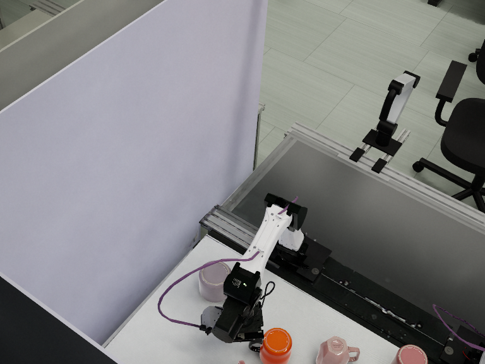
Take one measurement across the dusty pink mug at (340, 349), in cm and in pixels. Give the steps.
True span ≈ 10.7 cm
Opposite edges: (318, 349), (359, 349)
Apparent span = 359 − 318 = 41 px
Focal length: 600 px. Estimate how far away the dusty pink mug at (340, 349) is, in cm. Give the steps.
Depth = focal length × true span ÷ apparent span = 600 × 10.7 ÷ 41 = 156.6 cm
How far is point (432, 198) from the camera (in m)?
2.111
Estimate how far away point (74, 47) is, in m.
1.298
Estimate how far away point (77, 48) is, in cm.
130.8
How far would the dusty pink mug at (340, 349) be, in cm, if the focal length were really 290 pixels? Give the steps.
Depth = focal length × true span ÷ apparent span = 290 × 10.7 ÷ 41 = 75.7 cm
